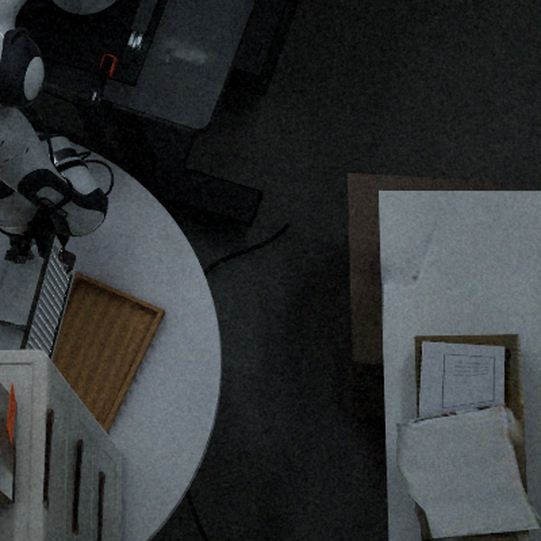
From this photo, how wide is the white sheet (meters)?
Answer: 0.14
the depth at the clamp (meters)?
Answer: 3.91
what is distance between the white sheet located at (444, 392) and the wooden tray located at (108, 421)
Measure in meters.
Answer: 0.59
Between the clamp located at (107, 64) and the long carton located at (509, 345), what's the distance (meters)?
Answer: 0.84
